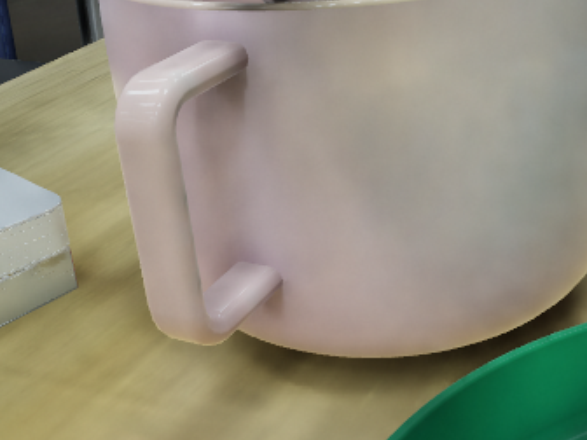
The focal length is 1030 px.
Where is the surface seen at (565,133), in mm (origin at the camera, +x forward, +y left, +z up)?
(207, -54, 17)

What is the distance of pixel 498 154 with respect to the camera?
0.660ft

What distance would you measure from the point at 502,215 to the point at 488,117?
0.88 inches

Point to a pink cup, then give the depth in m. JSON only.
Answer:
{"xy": [311, 175], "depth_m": 0.201}

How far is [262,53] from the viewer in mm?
193

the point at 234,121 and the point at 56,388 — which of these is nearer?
the point at 234,121

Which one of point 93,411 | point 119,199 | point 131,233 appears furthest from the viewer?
point 119,199

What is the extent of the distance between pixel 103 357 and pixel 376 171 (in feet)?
0.31

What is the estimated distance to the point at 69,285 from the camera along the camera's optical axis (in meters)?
0.28

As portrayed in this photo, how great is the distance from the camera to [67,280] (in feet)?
0.93

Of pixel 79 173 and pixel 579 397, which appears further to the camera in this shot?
pixel 79 173

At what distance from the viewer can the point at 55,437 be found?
225mm

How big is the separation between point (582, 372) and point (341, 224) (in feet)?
0.18

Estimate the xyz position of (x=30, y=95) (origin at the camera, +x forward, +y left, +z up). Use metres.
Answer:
(0.463, 0.119, 0.057)

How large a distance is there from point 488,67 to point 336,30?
1.16 inches

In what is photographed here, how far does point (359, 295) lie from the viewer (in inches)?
8.46

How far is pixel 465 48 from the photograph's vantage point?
0.19 m

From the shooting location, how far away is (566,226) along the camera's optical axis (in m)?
0.22
